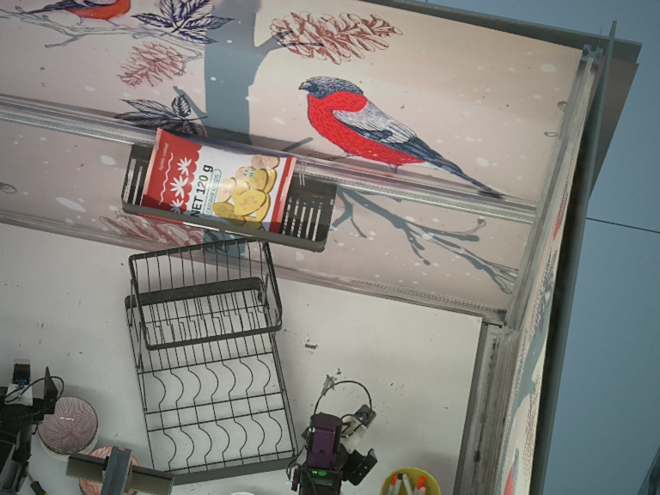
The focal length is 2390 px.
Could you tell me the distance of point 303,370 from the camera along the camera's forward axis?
4771mm

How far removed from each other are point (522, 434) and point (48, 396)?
39.75 inches

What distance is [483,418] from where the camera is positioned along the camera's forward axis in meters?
4.801

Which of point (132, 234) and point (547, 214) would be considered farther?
point (132, 234)

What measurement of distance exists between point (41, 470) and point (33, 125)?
668 mm

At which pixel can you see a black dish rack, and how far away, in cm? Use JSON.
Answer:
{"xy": [202, 289], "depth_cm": 478.4}

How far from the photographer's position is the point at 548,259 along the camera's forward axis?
13.399ft

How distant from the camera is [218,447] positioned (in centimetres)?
467.7

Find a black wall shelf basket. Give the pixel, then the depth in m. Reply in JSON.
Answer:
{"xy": [296, 181], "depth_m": 4.522}

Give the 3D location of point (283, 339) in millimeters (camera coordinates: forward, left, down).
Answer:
(4801, 94, 186)

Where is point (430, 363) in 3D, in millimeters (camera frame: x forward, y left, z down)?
(4798, -201, 234)

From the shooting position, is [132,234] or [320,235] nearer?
[320,235]

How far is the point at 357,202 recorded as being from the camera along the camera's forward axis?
4.669 m

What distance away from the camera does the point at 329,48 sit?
4255 mm

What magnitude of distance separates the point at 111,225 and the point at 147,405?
41.3 cm

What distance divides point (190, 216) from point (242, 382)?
0.421 metres

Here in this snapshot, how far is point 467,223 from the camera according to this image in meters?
4.644

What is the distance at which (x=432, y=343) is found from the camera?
4821mm
